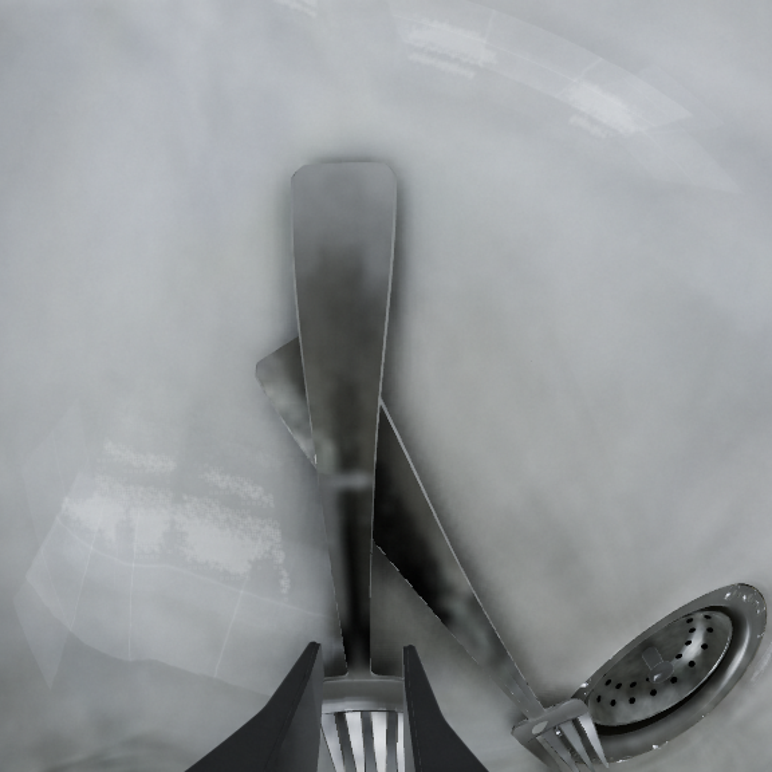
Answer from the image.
hmm, the point at column 223, row 633... left of my hand or right?
left
lateral/vertical alignment correction for the point at column 689, row 520
9.5 centimeters right, 3.1 centimeters up
the point at column 405, row 589 relative to the jaws, all three axes please
1.1 centimeters right, 1.9 centimeters up, 0.7 centimeters forward
Along the approach vector, what's the offset from the TCP to the point at column 223, row 633?
0.6 centimeters
